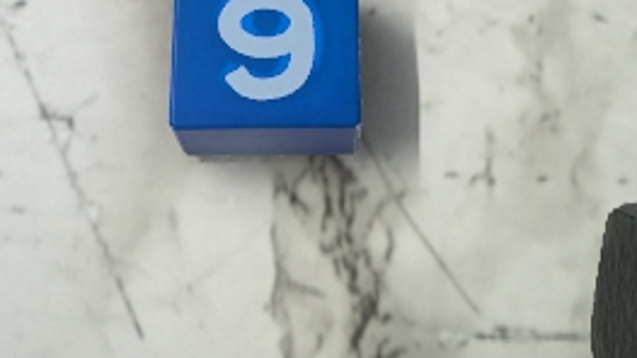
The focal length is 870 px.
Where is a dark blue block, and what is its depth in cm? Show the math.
Location: (233, 90)
Edge pixels: (171, 58), (360, 58)
Apparent size = 360 - 171 = 189 px
Actual size: about 3.0 cm
Distance = focal length * actual size / apparent size = 870 * 3.0 / 189 = 13.8 cm
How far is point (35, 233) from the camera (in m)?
0.145
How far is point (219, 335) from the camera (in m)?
0.140
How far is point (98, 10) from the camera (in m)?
0.157
